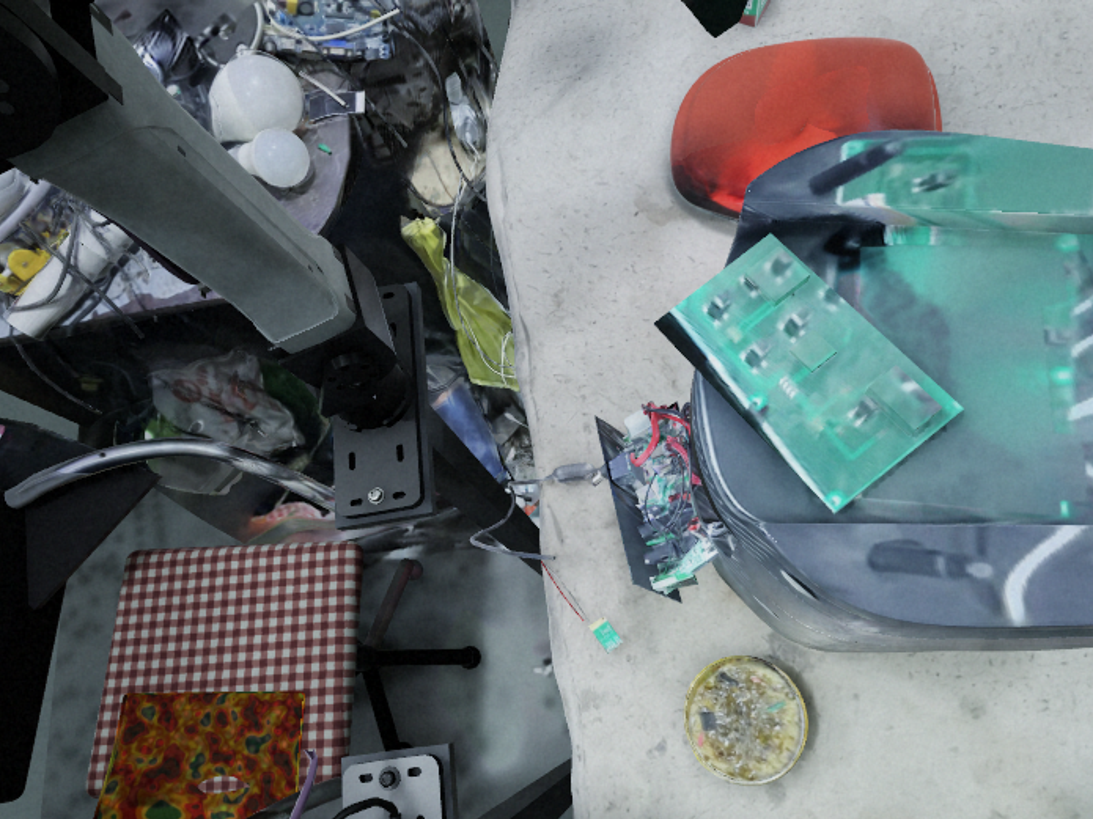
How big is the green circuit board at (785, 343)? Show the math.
Actual size ≈ 11.5 cm
Edges: (718, 272), (898, 461)
Size in the image = √((898 - 718)² + (461 - 272)²) = 261 px
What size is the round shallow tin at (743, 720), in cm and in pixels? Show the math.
Actual size ≈ 8.0 cm
Edges: (684, 720), (807, 720)
Size in the image = 807 - 684 = 123 px
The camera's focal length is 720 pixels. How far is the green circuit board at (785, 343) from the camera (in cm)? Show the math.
Depth = focal length · actual size / size in the image = 720 · 11.5 / 261 = 31.7 cm
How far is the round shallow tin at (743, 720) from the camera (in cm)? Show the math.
Depth = focal length · actual size / size in the image = 720 · 8.0 / 123 = 46.8 cm
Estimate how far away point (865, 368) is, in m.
0.309
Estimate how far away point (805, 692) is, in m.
0.500
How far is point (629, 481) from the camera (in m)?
0.448
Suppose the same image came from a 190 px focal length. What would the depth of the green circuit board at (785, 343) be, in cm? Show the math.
Depth = focal length · actual size / size in the image = 190 · 11.5 / 261 = 8.4 cm
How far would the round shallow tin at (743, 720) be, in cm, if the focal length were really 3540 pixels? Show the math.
Depth = focal length · actual size / size in the image = 3540 · 8.0 / 123 = 230.2 cm
